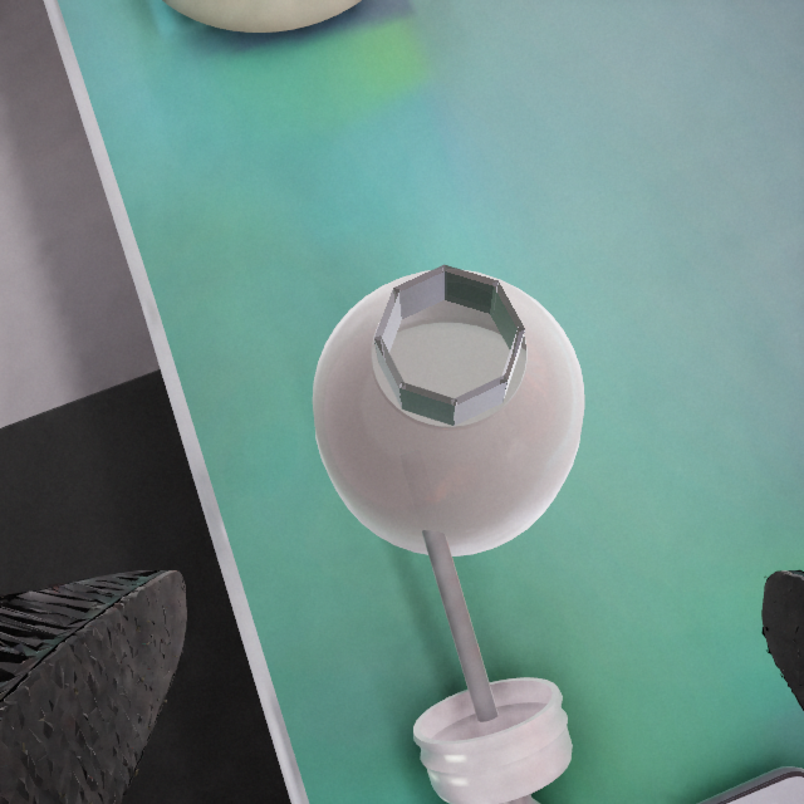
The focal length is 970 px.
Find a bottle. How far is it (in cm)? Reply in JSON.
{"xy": [462, 432], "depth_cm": 19.7}
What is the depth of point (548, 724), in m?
0.213
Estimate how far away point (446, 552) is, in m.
0.222
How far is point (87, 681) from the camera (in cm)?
10.0
